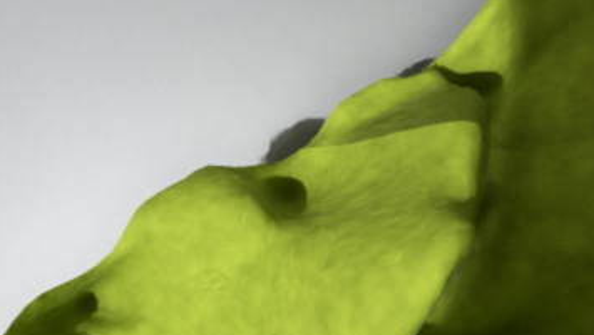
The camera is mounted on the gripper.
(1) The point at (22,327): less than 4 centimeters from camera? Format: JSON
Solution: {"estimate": false}
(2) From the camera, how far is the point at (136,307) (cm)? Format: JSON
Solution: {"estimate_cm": 9.8}
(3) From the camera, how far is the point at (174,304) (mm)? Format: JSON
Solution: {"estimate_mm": 95}
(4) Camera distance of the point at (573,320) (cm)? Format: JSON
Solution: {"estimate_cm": 8.2}
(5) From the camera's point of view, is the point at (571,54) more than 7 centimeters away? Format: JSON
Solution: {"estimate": true}
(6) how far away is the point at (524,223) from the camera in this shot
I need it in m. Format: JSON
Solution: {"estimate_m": 0.081}
